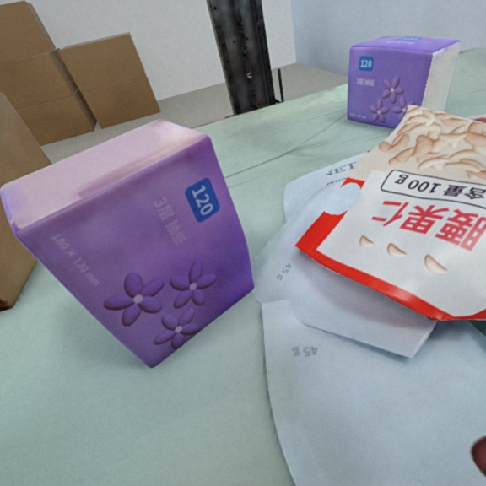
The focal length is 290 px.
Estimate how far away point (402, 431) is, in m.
0.139
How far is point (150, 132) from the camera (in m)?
0.174
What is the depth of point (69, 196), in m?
0.127
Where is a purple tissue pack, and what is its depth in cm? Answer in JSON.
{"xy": [154, 244], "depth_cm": 15.9}
